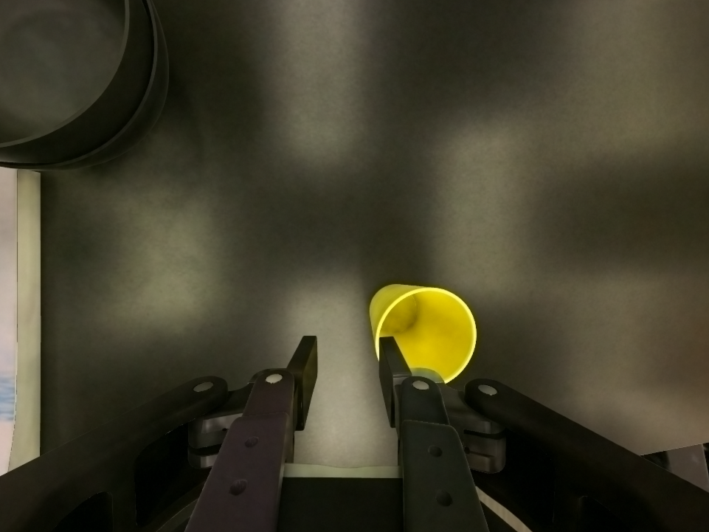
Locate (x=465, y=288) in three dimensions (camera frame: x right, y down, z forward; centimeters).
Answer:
(12.2, 2.5, 27.4)

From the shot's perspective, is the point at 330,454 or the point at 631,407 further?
the point at 631,407

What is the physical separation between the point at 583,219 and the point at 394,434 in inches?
12.84

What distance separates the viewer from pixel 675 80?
28.0 centimetres

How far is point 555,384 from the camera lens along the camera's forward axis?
0.30 meters

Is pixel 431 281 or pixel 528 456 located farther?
pixel 431 281

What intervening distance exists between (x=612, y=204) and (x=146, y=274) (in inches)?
19.82

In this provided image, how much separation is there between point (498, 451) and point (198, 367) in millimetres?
269

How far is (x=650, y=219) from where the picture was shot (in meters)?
0.29

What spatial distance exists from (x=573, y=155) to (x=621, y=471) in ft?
1.11

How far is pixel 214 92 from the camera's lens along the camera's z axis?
0.22m

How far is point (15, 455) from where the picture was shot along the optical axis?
21.4 cm

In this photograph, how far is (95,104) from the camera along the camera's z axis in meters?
0.14

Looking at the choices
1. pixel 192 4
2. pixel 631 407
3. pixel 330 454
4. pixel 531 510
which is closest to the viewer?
pixel 531 510

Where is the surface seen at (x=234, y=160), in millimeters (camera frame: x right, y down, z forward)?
(-114, -100, 230)

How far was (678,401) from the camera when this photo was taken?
0.33 m

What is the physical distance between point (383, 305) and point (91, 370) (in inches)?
11.27

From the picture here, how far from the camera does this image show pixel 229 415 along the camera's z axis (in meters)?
0.07

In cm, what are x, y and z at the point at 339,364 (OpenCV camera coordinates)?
(-1.7, 10.6, 26.4)

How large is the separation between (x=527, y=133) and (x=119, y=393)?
495mm

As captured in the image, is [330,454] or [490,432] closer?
[490,432]

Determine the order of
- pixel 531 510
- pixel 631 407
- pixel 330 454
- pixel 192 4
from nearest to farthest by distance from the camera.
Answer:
pixel 531 510, pixel 192 4, pixel 330 454, pixel 631 407

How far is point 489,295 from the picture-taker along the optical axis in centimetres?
27.8
